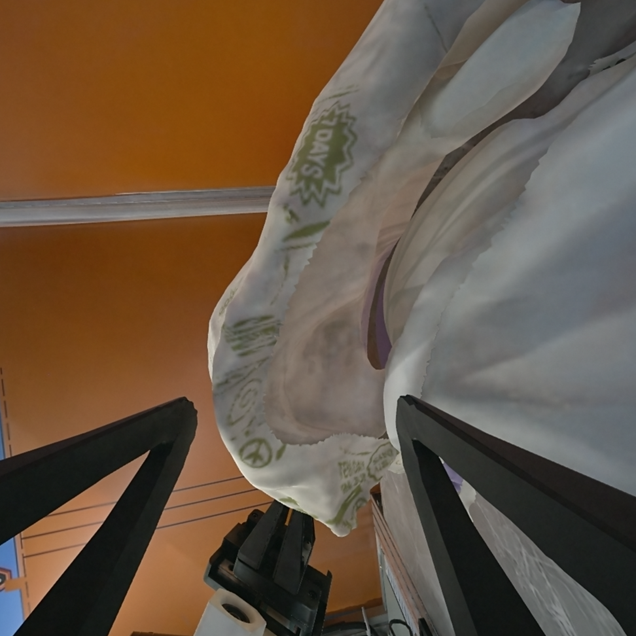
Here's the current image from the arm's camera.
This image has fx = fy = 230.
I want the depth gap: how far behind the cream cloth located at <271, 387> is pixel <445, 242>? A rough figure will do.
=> That's about 3 centimetres.
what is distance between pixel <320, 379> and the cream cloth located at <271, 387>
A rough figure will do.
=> 4 centimetres
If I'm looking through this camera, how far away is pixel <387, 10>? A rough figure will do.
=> 8 centimetres.
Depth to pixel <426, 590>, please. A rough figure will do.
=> Approximately 35 centimetres.
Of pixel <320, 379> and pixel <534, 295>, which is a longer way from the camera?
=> Pixel <320, 379> is farther.
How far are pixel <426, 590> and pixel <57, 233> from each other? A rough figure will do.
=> Straight line: 93 centimetres.
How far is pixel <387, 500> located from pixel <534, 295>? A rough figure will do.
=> ~56 centimetres
